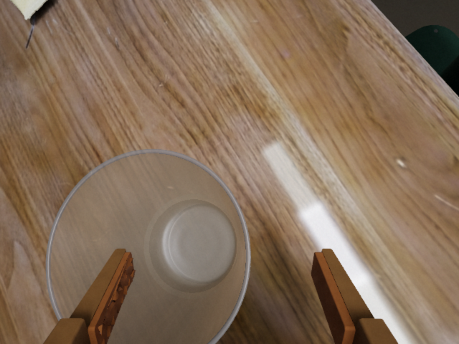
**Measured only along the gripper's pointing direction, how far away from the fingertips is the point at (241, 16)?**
201 mm.

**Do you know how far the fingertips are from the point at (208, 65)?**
190 mm.

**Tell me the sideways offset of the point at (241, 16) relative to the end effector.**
13 mm to the right.

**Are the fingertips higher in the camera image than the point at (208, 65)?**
No.

